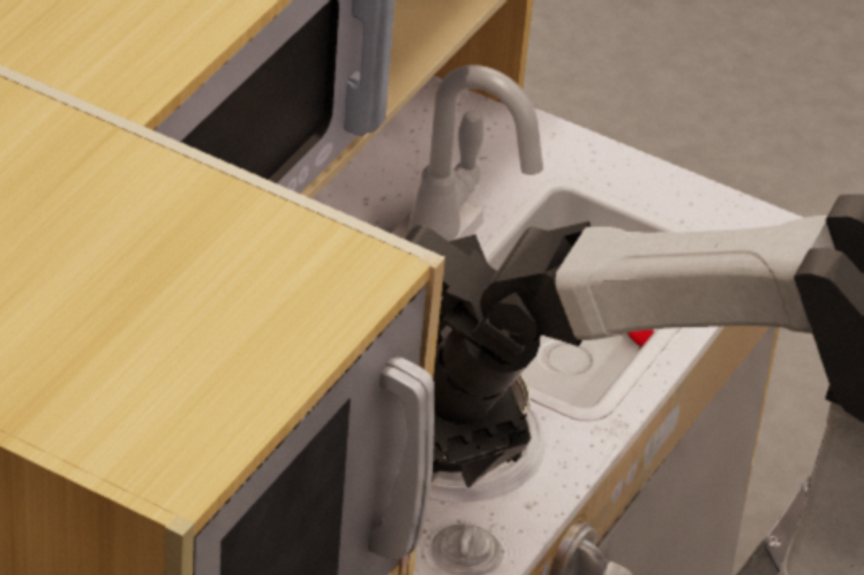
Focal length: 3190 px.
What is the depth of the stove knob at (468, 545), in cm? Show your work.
Physical size ≈ 3.8 cm
Edges: (441, 545), (490, 545)
Apparent size = 490 − 441 = 49 px
Distance = focal length × physical size ÷ apparent size = 3190 × 3.8 ÷ 49 = 247.4 cm
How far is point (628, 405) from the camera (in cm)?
255.8
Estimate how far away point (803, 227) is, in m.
2.050
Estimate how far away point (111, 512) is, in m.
1.832
